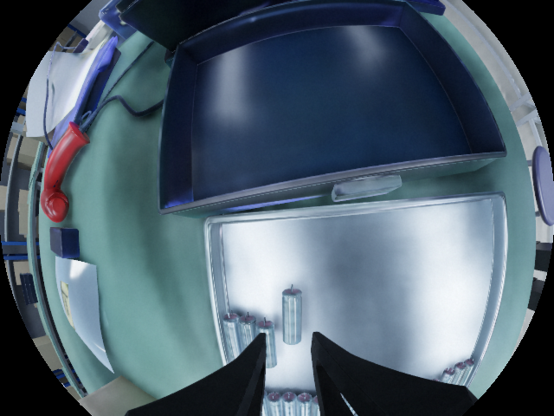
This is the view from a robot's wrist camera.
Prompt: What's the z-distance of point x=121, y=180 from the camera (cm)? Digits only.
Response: 18.3

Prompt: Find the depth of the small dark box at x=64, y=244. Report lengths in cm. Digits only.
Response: 18.0

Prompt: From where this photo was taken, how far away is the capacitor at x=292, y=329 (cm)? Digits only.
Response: 11.0

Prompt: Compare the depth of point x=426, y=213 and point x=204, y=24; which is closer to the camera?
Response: point x=426, y=213

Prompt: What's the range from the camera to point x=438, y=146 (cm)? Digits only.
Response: 10.8

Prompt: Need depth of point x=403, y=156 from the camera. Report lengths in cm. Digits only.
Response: 11.5

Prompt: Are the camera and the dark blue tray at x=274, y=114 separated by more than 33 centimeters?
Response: No.

